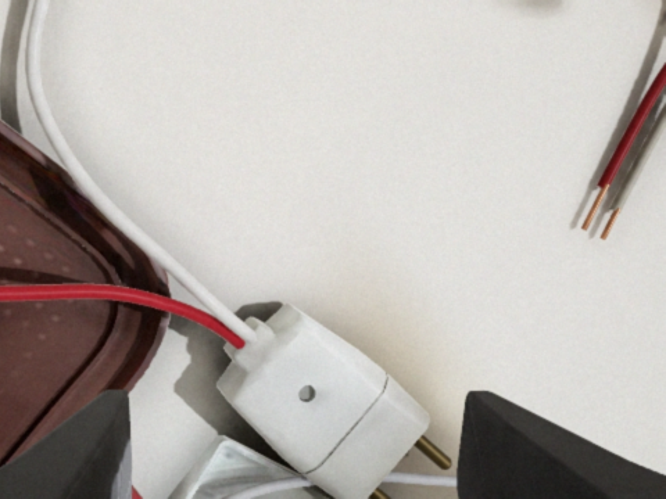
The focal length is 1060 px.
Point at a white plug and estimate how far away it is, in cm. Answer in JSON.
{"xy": [378, 424], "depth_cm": 27.8}
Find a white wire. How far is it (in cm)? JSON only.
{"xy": [182, 273], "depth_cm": 25.1}
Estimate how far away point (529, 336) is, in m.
0.308
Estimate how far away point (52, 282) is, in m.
0.261
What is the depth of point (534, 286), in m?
0.305
